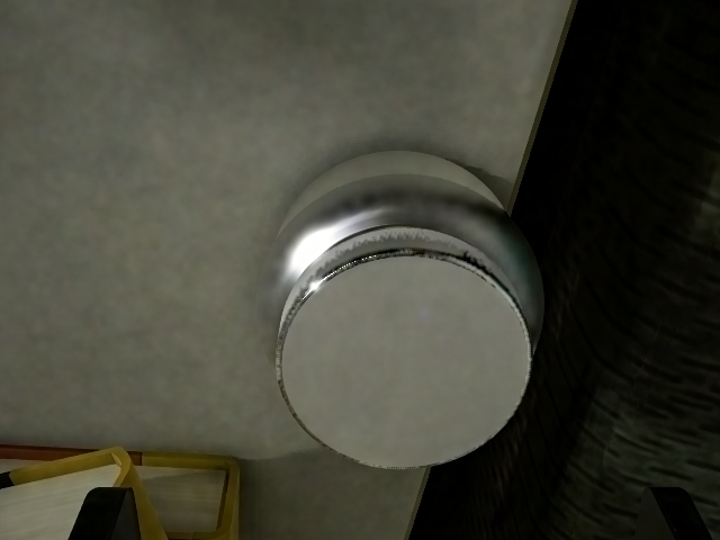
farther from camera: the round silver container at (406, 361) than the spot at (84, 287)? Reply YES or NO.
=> NO
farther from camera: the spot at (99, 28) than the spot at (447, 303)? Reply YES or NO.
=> YES
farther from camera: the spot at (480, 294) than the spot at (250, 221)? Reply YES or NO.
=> NO
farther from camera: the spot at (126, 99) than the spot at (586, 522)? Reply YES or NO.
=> NO
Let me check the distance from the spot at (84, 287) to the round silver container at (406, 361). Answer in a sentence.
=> Measured in 3D, the distance from the spot at (84, 287) to the round silver container at (406, 361) is 11.8 cm.
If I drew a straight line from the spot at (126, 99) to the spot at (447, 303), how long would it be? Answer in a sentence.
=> The distance from the spot at (126, 99) to the spot at (447, 303) is 11.4 cm.
